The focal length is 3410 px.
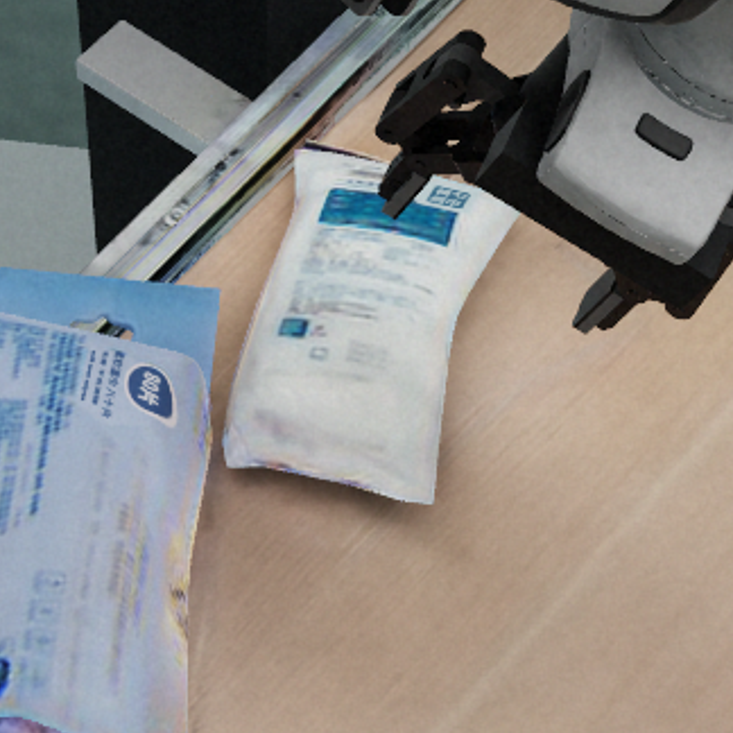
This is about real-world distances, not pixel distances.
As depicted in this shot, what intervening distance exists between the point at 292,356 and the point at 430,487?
8.7cm

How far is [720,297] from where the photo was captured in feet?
5.25

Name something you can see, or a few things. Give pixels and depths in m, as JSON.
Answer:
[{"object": "white plastic pack", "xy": [354, 306], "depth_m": 1.550}]

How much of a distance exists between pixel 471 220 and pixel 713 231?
34.6 cm

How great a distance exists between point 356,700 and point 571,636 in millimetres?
99

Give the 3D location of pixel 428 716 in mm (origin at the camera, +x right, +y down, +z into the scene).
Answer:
(26, 149, 1470)

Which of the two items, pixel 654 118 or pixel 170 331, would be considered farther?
pixel 170 331

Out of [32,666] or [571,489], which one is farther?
[571,489]

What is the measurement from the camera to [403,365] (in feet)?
5.04

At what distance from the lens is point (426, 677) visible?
4.859 ft

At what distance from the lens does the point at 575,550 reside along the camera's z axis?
1.52 metres

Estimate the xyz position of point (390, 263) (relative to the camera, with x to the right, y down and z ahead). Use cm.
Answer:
(1.1, -4.7, 156.4)

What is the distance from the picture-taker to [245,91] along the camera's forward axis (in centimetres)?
189.8

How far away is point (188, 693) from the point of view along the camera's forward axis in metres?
1.47

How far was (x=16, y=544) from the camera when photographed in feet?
4.58

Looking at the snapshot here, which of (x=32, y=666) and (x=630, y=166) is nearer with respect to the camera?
(x=630, y=166)

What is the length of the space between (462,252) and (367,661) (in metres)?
0.21

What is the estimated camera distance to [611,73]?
4.005 feet
